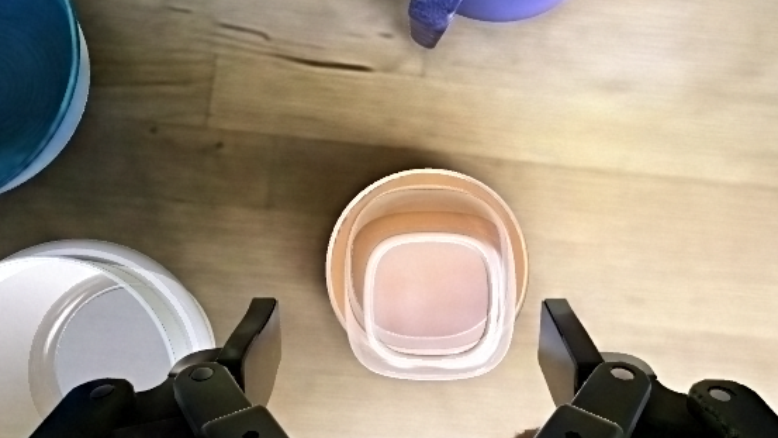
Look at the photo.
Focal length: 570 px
fingertips → the spot at pixel (x=456, y=88): 0.116 meters
fingertips → the spot at pixel (x=334, y=338): 0.072 meters
fingertips → the spot at pixel (x=62, y=95): 0.179 meters
